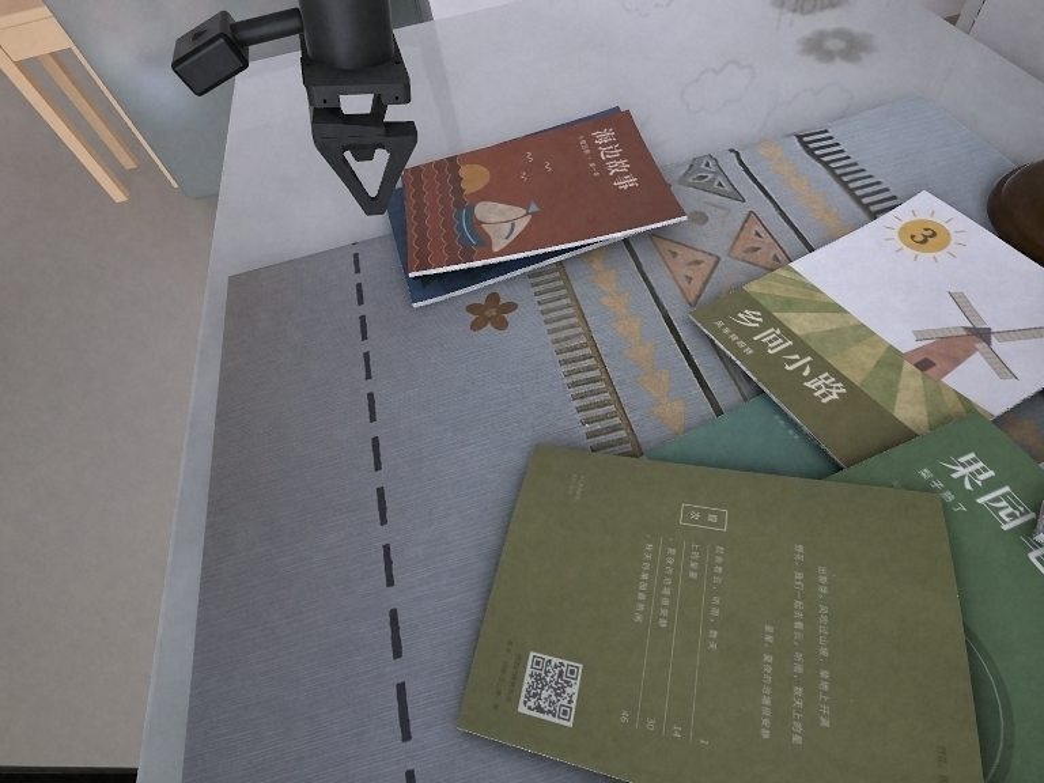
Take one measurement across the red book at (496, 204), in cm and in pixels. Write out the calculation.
Real span ≈ 22.6 cm
Endpoints: (406, 227), (656, 164)
Span in the image = √((656 - 406)² + (227 - 164)²) = 258 px
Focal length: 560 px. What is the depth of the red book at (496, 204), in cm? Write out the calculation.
Distance = focal length · real span / span in the image = 560 · 22.6 / 258 = 49.1 cm
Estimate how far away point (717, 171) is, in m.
0.51
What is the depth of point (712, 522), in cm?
31.4
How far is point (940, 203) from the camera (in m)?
0.44
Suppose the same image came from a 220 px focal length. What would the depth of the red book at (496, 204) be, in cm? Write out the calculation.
Distance = focal length · real span / span in the image = 220 · 22.6 / 258 = 19.3 cm
